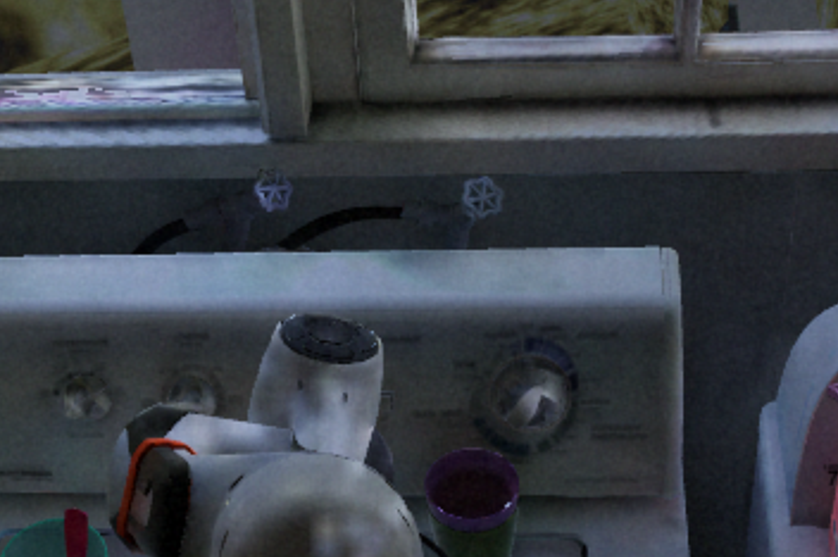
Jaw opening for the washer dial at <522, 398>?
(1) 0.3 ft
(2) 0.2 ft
(2)
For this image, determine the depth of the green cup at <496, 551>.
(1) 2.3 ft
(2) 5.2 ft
(2)
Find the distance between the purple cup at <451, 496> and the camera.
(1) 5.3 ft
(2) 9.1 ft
(1)
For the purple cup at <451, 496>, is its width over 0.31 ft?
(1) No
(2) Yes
(1)
